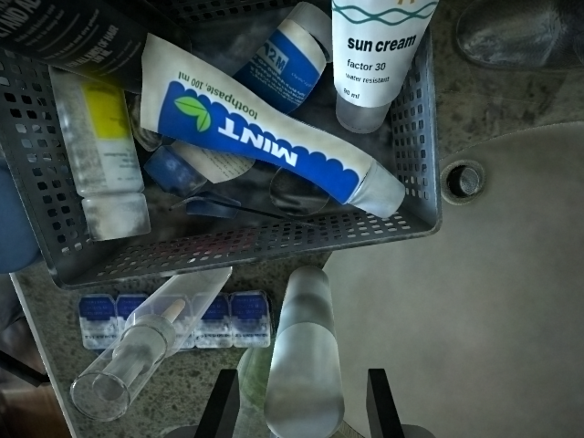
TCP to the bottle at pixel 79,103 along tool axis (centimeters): 6.1
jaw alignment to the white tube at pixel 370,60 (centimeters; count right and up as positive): (3.2, 14.7)
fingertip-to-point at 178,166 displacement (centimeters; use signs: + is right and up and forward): (-8.0, 9.5, 6.9)
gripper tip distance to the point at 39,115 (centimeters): 20.8
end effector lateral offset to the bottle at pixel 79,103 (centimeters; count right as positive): -12.9
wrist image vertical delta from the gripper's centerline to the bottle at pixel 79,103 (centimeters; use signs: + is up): 13.1
